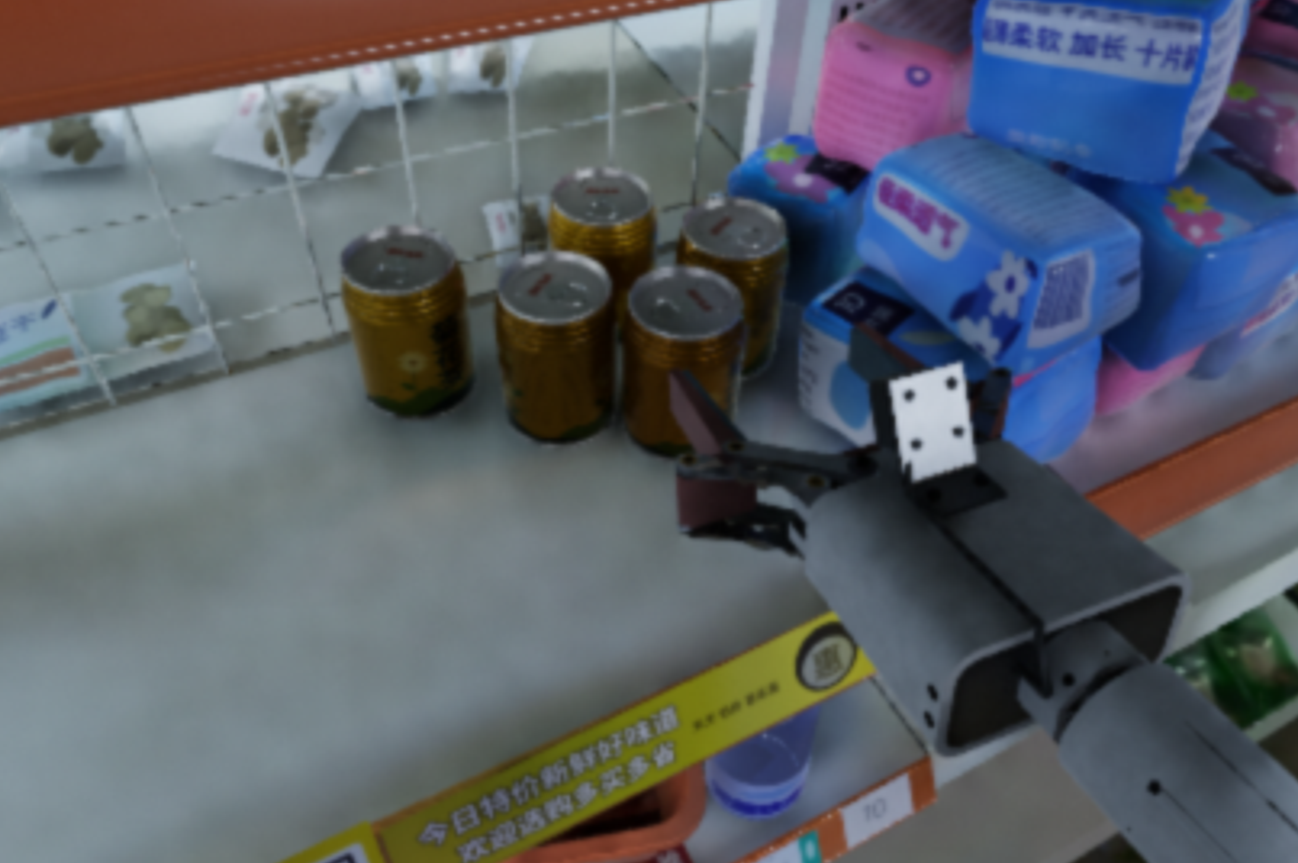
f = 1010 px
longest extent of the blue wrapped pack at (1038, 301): 138 mm
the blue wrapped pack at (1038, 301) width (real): 88 mm
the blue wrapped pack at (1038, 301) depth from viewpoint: 464 mm
